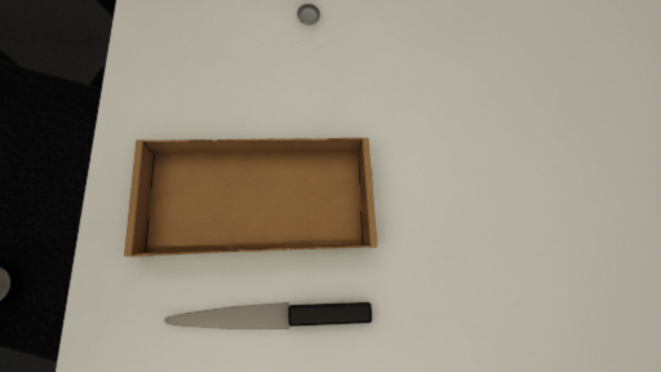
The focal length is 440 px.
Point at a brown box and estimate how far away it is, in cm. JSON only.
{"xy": [338, 211], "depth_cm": 50.0}
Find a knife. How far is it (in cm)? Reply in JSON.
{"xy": [253, 320], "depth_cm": 46.5}
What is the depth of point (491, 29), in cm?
58.1
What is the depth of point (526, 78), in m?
0.566
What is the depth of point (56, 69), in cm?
131.8
